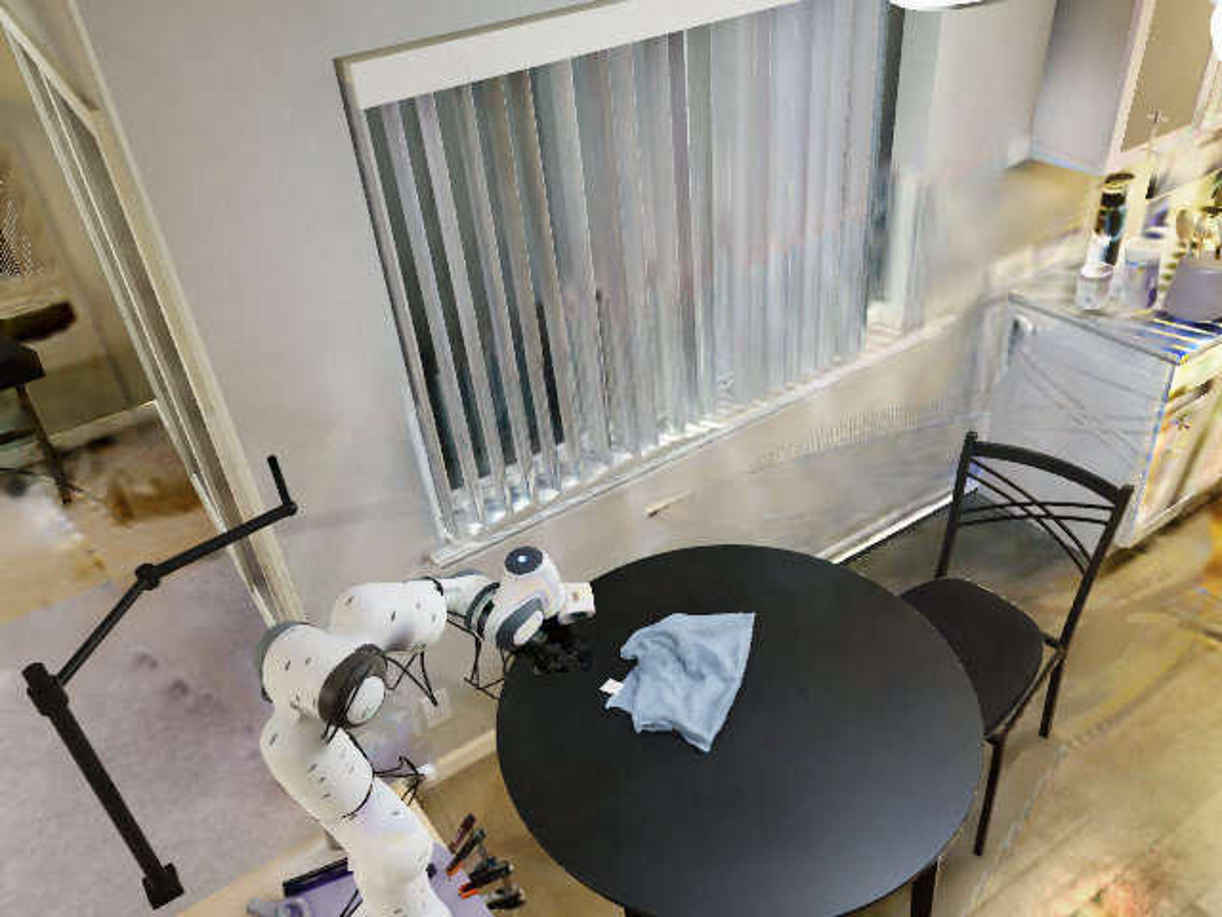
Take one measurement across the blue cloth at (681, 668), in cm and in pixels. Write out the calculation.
Physical size ≈ 30.1 cm
Edge pixels: (620, 650), (740, 686)
Apparent size = √((740 - 620)² + (686 - 650)²) = 125 px
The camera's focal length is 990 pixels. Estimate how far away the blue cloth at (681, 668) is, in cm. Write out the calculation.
Depth = focal length × physical size / apparent size = 990 × 30.1 / 125 = 238.4 cm
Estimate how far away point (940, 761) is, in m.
2.06
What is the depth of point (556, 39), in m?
2.06
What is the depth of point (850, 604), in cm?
245.4
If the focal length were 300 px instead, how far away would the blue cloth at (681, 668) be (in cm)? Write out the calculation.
Depth = focal length × physical size / apparent size = 300 × 30.1 / 125 = 72.2 cm
